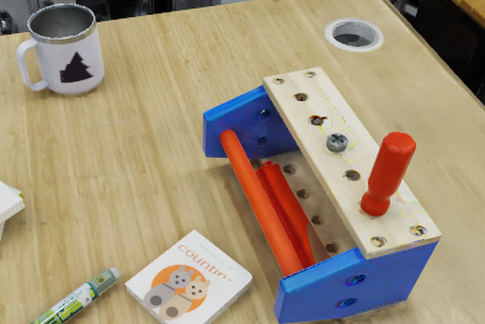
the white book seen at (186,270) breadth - 4.0 inches.
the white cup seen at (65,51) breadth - 4.3 inches.
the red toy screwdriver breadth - 0.9 inches.
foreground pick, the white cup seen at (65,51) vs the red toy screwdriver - The red toy screwdriver.
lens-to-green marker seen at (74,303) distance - 21.0 inches.
